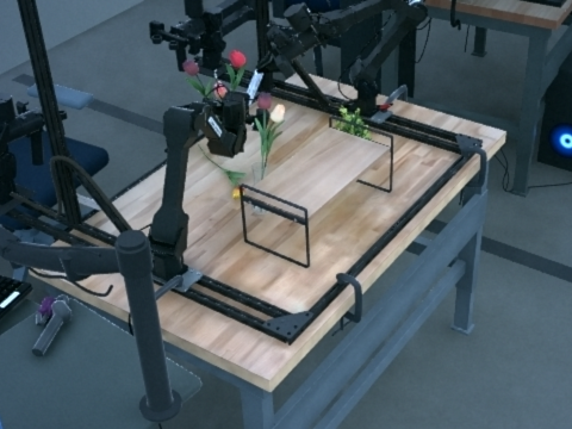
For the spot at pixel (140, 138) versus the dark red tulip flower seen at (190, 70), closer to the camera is the dark red tulip flower seen at (190, 70).
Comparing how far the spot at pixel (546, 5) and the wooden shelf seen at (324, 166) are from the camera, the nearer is the wooden shelf seen at (324, 166).
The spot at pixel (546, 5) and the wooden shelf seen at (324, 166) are 1.56 m apart.
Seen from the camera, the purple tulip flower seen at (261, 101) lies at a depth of 2.39 m.
